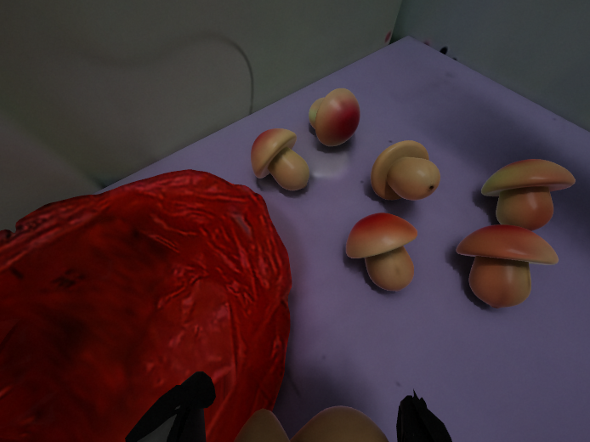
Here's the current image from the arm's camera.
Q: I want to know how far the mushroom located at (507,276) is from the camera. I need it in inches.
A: 7.1 inches.
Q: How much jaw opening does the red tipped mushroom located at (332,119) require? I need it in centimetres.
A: 6.0 centimetres.
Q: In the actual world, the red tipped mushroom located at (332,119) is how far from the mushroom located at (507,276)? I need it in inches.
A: 9.3 inches.
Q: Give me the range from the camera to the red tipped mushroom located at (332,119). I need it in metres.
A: 0.247 metres.
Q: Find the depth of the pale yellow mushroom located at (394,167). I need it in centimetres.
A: 22.1 centimetres.
